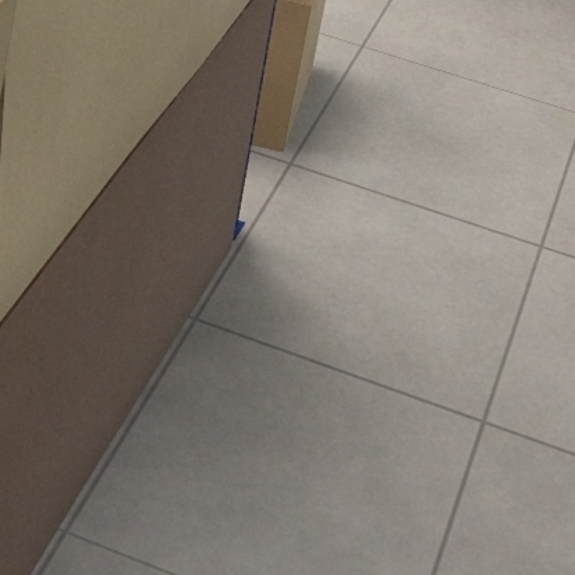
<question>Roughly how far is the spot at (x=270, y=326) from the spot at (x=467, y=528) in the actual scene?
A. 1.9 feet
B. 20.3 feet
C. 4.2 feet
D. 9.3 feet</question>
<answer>A</answer>
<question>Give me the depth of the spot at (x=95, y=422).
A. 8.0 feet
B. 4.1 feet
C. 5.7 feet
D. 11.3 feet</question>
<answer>A</answer>
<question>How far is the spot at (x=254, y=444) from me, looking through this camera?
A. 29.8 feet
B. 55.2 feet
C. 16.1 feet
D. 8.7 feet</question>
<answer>D</answer>
